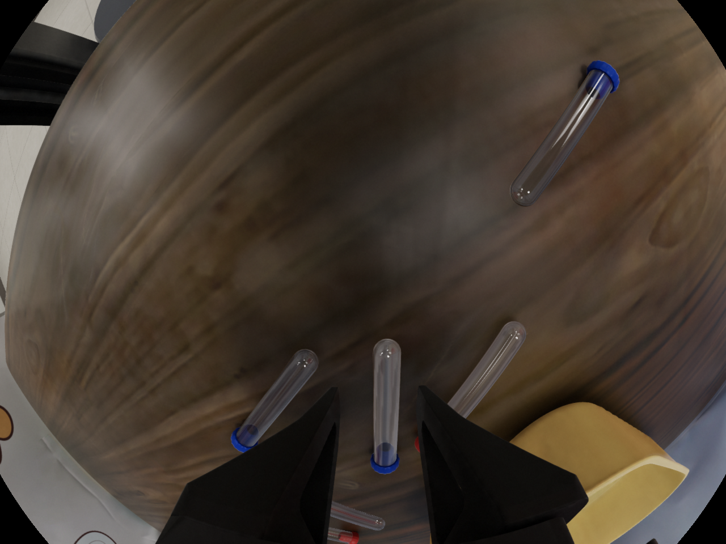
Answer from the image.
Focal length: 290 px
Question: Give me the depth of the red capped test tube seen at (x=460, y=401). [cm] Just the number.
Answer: 11.4

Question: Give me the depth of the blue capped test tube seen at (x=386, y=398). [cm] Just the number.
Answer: 11.2

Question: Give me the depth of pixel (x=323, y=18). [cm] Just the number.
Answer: 8.0

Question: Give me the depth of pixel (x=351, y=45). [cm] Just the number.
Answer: 8.3

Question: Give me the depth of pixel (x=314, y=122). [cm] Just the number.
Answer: 9.3

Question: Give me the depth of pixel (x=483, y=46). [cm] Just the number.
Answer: 8.0

